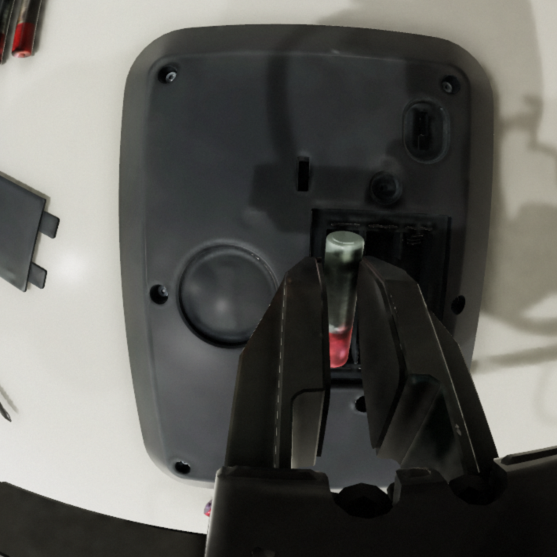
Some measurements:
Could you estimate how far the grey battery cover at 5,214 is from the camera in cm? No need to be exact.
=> 14
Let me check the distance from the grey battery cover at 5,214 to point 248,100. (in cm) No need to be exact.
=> 12
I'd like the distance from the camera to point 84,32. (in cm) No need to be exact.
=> 13
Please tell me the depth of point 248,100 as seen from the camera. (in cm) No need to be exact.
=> 11
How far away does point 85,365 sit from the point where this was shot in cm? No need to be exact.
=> 16
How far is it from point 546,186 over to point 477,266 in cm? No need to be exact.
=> 5
